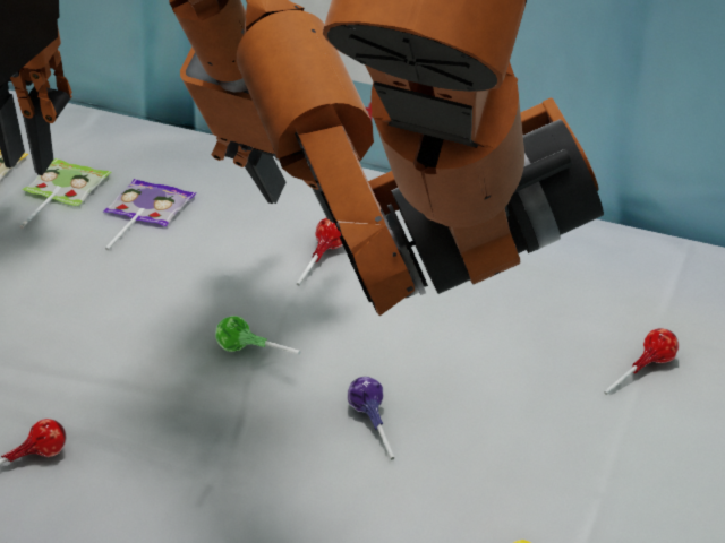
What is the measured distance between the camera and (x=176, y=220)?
72.05 inches

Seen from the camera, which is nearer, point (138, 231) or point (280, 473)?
point (280, 473)

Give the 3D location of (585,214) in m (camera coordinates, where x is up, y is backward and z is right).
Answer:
(0.031, -1.229, 0.122)

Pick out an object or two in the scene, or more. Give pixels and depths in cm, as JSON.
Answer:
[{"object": "purple round lollipop", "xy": [361, 391], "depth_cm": 159.7}, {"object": "red round lollipop", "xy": [42, 434], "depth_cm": 153.7}, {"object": "green round lollipop", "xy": [236, 333], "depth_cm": 165.6}, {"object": "purple flat wrapped lollipop", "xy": [169, 199], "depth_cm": 184.2}, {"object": "green flat wrapped lollipop", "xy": [67, 190], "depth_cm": 185.4}]

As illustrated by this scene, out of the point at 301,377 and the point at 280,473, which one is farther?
the point at 301,377

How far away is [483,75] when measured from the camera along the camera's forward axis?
0.872 m

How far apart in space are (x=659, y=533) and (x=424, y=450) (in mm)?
178

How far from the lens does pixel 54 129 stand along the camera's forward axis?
1.951m

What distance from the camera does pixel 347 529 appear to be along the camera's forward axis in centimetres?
149.9

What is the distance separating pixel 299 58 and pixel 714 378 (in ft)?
1.649

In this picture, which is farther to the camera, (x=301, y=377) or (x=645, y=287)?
(x=645, y=287)

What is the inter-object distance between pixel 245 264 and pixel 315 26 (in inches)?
17.89

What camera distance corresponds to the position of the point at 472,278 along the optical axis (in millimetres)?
1231

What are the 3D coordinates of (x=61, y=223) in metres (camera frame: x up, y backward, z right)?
(0.039, -1.818, -0.244)

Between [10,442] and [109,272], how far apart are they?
233mm

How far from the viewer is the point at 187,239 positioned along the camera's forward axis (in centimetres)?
180.5

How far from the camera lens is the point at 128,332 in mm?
1688

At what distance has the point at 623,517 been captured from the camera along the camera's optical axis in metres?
1.523
